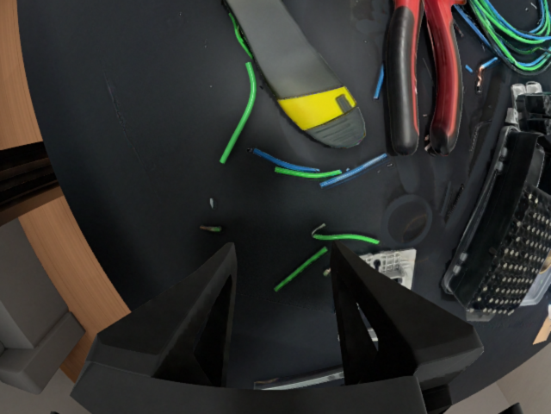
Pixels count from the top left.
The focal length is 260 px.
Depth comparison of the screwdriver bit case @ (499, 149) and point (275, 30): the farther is the screwdriver bit case @ (499, 149).
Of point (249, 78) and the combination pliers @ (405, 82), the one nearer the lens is the combination pliers @ (405, 82).
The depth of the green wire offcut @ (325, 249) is 19 cm.
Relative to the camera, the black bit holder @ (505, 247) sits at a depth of 14 cm.
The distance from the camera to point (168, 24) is 15 cm.
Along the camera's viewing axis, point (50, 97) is 16 cm out.
